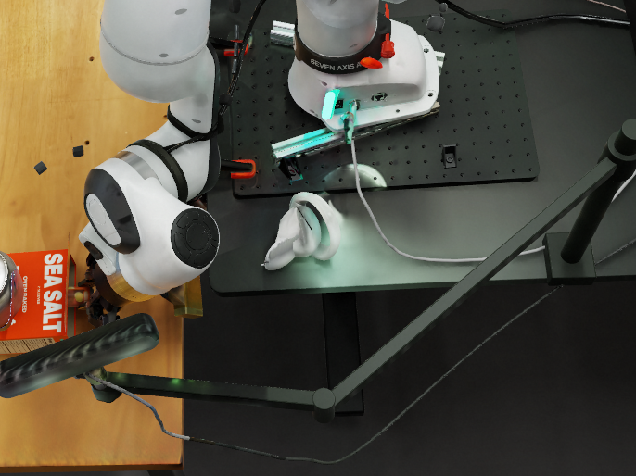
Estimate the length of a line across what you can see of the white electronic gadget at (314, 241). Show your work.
Actual size ≈ 9.1 cm
Edges: (279, 226), (336, 251)
Apparent size = √((336 − 279)² + (251 − 226)²) = 62 px
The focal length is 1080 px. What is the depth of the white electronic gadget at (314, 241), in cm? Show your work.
Distance from the camera = focal length × actual size / apparent size = 1080 × 9.1 / 62 = 158.5 cm
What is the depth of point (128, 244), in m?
1.279
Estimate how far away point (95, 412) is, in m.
1.509
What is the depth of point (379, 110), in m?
1.600
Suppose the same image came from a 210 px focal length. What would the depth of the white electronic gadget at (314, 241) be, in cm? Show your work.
Distance from the camera = focal length × actual size / apparent size = 210 × 9.1 / 62 = 30.8 cm
